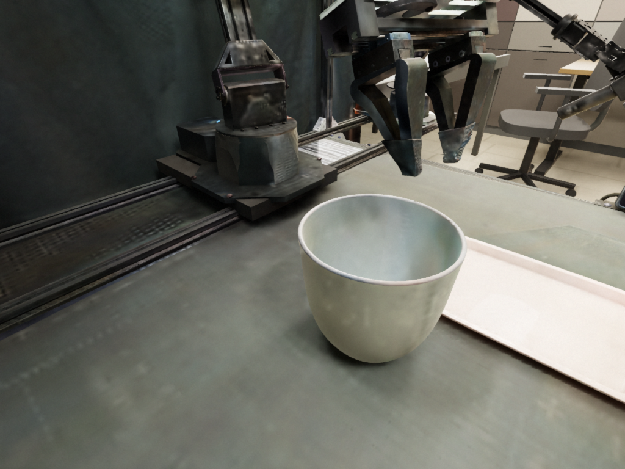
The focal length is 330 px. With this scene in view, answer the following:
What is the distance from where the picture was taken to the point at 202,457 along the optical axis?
0.222 m

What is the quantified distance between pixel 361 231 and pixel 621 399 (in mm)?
230

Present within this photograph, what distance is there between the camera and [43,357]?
0.948 ft

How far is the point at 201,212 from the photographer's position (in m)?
0.509

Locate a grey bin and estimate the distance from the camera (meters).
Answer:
(408, 278), 0.319 meters

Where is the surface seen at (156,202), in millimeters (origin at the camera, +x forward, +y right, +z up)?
(537, -251, 52)

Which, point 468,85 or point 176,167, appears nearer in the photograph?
point 468,85

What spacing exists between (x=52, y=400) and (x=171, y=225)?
10.27 inches

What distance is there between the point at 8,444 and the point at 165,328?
12.4 cm

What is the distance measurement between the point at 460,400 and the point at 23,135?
581mm

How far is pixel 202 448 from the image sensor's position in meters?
0.227

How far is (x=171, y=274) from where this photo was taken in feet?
1.254

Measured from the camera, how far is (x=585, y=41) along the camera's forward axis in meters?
0.628

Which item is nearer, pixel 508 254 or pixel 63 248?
pixel 508 254

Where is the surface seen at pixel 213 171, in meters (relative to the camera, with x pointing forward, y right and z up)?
(0.540, -0.160, 0.102)

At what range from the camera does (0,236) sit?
423mm

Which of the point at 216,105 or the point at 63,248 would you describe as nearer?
the point at 63,248

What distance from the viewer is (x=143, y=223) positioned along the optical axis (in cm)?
48.0
